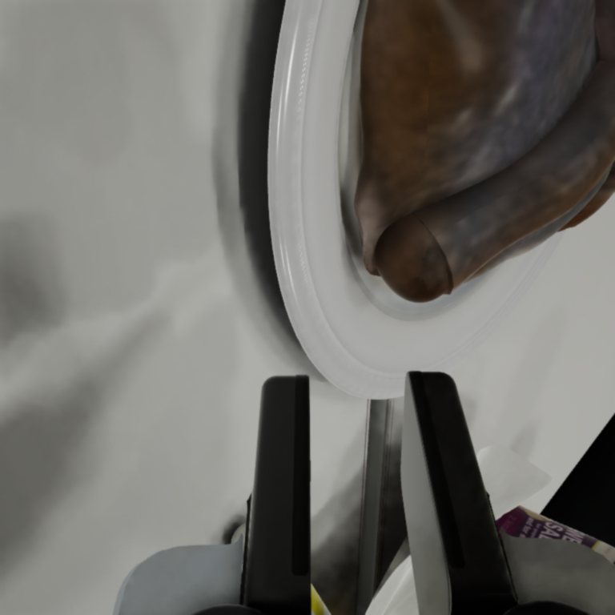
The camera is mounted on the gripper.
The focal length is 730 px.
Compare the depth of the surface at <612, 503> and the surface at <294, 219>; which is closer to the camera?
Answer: the surface at <294, 219>
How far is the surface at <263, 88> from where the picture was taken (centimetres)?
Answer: 13.8 cm
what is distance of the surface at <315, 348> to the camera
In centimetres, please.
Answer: 16.5 cm
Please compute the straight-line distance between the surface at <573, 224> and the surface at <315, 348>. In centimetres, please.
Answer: 12.2 cm
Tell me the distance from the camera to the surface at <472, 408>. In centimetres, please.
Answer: 30.7 cm
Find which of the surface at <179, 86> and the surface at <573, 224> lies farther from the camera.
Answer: the surface at <573, 224>
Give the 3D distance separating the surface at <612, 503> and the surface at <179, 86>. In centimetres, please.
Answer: 69.2 cm
